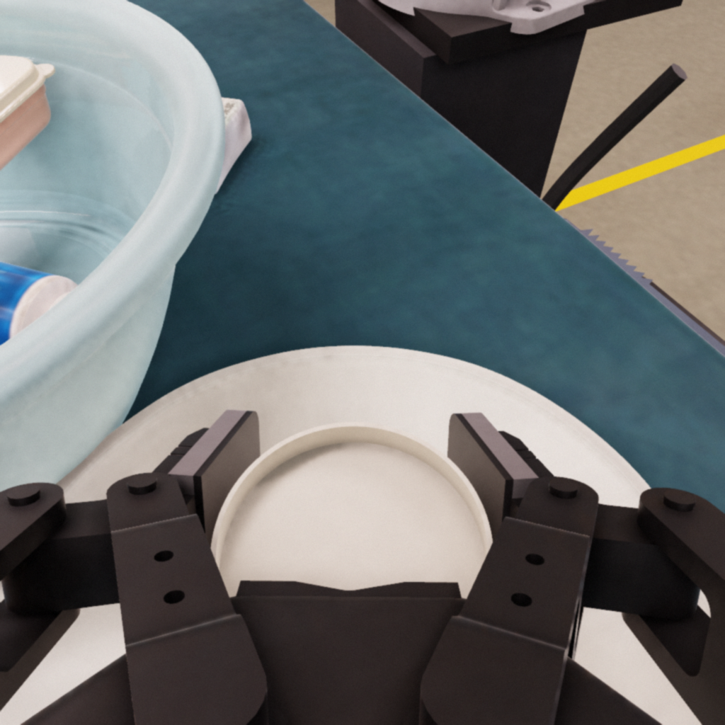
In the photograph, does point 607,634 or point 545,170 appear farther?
point 545,170

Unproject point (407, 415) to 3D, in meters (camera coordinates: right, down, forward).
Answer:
(0.016, 0.019, 0.222)

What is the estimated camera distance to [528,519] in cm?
10.1

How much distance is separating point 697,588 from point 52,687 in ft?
0.530

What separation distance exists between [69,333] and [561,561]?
0.110 metres

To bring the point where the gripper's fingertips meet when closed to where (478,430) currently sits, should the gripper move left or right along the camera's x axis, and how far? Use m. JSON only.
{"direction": "right", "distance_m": 0.028}

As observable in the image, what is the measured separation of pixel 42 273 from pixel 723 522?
0.205 m

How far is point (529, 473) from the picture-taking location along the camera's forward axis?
119mm

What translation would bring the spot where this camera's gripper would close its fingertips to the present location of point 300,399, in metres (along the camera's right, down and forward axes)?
(-0.020, -0.008, 0.070)

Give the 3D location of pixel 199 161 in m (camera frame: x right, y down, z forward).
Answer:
(-0.046, -0.056, 0.174)

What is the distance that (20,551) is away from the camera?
9.6cm

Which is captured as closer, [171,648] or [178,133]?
[171,648]

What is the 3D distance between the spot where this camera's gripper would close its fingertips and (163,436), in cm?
8.7

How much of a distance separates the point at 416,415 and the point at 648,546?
0.400 ft

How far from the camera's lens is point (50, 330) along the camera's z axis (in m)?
0.135

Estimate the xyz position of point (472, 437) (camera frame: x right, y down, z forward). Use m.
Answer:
(0.024, 0.016, 0.135)

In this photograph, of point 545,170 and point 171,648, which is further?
point 545,170

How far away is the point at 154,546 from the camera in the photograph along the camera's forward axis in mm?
84

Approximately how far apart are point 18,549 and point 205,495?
3.3 cm

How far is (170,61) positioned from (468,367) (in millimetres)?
148

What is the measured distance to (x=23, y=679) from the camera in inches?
3.86

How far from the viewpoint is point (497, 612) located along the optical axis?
0.237 feet

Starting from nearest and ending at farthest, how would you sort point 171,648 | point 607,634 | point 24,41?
point 171,648 < point 607,634 < point 24,41

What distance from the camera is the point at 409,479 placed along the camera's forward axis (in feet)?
0.432

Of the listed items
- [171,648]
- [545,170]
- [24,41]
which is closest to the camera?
[171,648]

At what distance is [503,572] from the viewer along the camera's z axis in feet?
0.261

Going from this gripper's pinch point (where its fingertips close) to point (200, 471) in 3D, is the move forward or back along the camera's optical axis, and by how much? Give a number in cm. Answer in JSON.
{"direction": "back", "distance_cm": 3.6}
